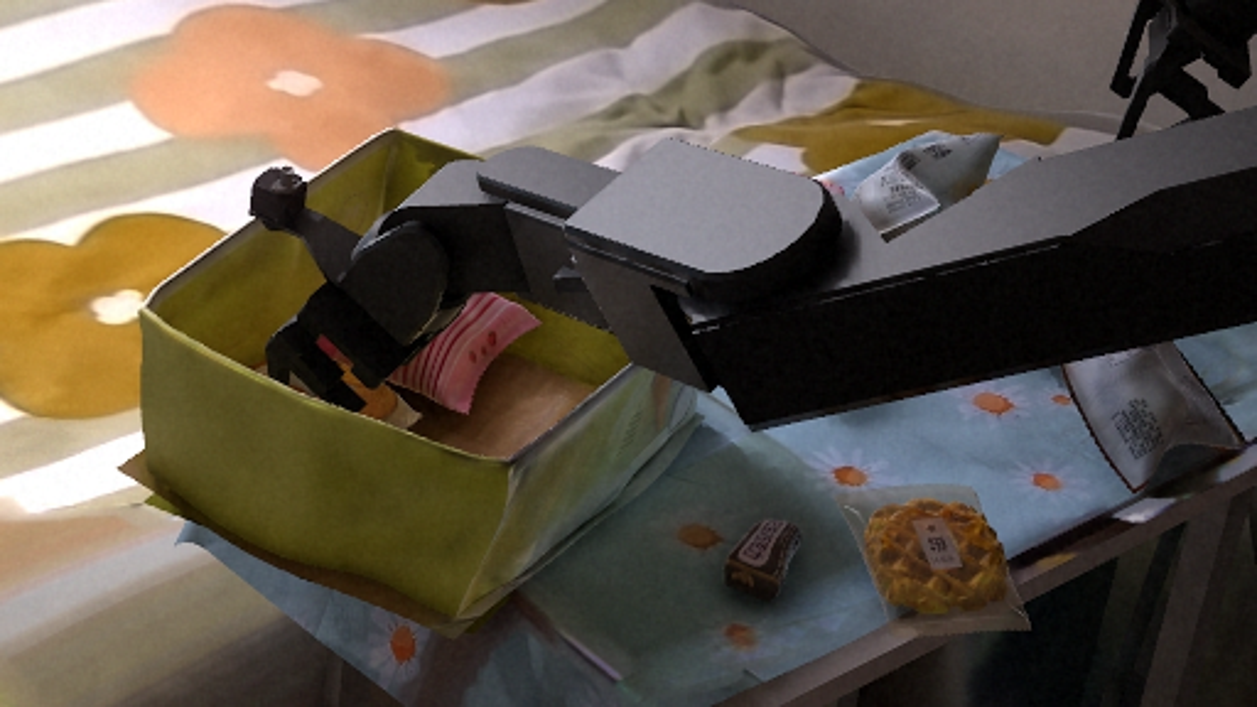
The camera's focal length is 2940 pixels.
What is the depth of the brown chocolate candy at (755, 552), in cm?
178.5
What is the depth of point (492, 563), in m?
1.710
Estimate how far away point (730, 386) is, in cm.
144.2
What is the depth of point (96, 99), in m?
2.593
